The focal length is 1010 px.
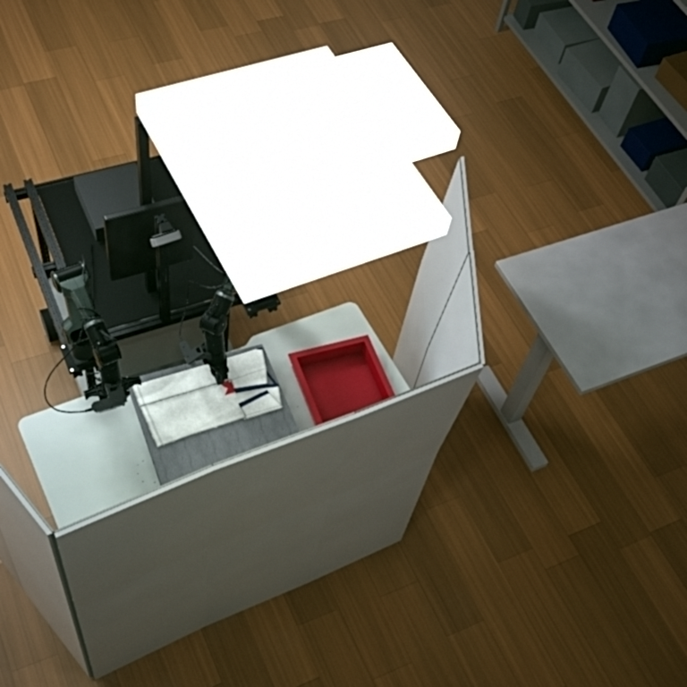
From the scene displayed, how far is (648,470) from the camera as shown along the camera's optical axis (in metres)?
4.17

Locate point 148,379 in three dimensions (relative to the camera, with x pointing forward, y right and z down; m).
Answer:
(3.182, -0.613, 0.114)

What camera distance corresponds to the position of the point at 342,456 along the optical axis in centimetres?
286.6

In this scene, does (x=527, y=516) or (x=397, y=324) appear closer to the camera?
(x=527, y=516)

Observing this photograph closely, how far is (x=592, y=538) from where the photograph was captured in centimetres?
396.8

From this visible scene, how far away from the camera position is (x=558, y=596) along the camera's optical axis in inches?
150.24

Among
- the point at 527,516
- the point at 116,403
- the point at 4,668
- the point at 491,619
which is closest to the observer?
the point at 116,403

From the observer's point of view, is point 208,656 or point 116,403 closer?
point 116,403

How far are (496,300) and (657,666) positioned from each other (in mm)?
1695

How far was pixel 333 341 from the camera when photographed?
11.298 ft

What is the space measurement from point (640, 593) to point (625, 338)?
101.2 centimetres

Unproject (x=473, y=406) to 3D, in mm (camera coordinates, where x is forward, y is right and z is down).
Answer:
(4246, 545, 264)

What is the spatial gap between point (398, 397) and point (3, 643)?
1757 millimetres

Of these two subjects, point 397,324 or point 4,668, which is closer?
point 4,668

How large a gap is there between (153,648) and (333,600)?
2.166 feet

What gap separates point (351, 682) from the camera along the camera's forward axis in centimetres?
354.2

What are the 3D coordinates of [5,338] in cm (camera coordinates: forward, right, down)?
(415.6, -138.3, -2.0)

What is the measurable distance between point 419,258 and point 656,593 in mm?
1776

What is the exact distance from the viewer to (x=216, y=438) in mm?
3095

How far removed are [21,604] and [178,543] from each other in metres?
1.03

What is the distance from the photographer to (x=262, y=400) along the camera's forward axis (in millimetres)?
3180

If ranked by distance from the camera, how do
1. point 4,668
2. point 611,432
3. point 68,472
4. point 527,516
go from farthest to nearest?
point 611,432 → point 527,516 → point 4,668 → point 68,472

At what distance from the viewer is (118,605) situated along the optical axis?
9.894 ft
